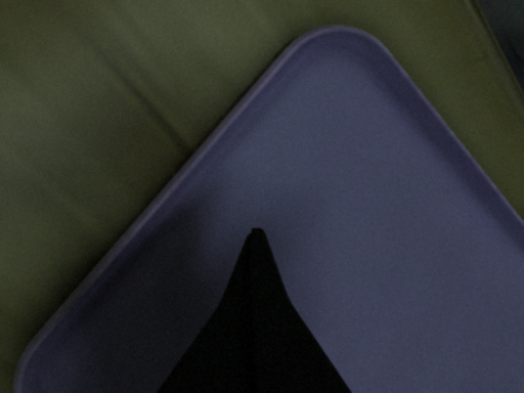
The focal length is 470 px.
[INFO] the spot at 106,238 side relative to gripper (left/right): left
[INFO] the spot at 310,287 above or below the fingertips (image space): below
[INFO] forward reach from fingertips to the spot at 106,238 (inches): 1.5
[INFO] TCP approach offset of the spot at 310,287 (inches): 1.7
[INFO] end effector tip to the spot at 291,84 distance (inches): 3.7
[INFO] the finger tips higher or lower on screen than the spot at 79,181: lower
